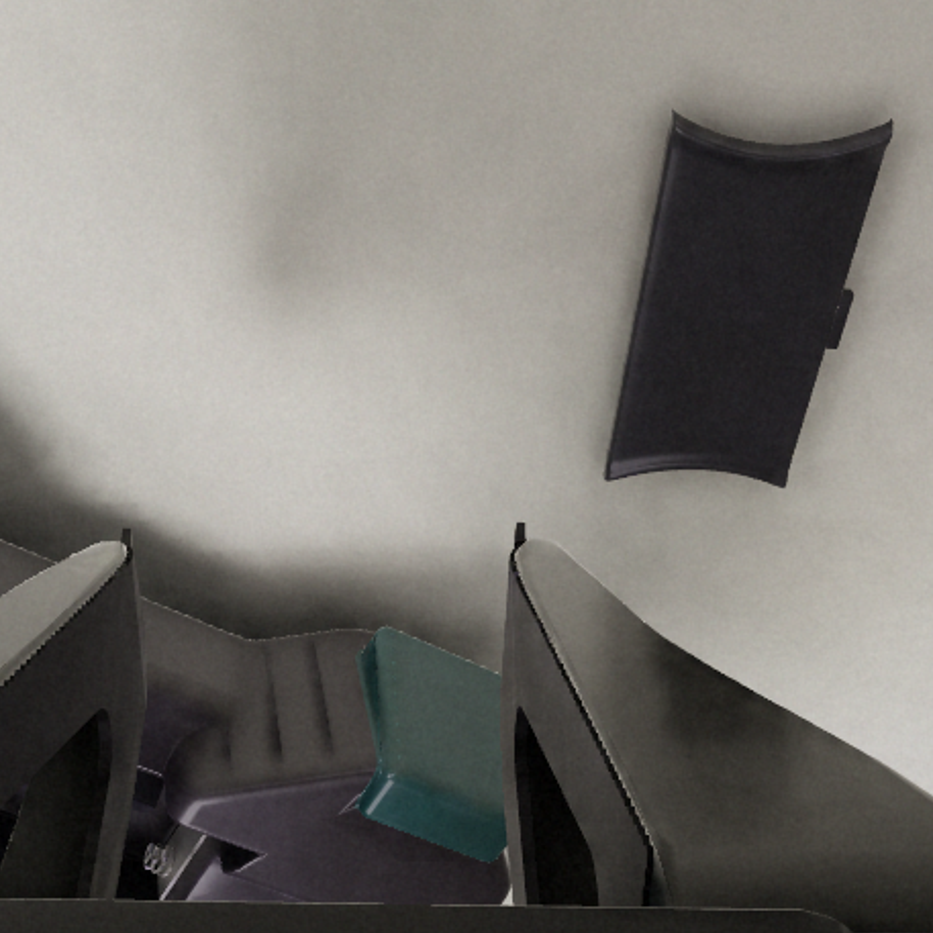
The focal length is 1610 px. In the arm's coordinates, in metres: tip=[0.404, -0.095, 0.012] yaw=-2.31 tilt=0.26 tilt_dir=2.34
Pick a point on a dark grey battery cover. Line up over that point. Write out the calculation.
Dark grey battery cover: at (721, 303)
Going straight down, the gripper lands at: (340, 325)
Offset right in the image: about 0.042 m
Offset up in the image: about 0.006 m
Image right, in the arm's axes = (cos(yaw), sin(yaw)) = (cos(-2.31), sin(-2.31)) = (-0.674, -0.739)
Image up, in the arm's axes = (-sin(yaw), cos(yaw)) = (0.739, -0.674)
Move = offset right * image right + offset up * image up = 0.042 * (-0.674, -0.739) + 0.006 * (0.739, -0.674) = (-0.024, -0.035) m
Target = tip + move = (0.404, -0.095) + (-0.024, -0.035) = (0.380, -0.130) m
Length of the move = sqrt((-0.024)^2 + (-0.035)^2) = 0.042 m
Lined up to begin with (within 0.02 m)? 0.042 >= 0.02, so no
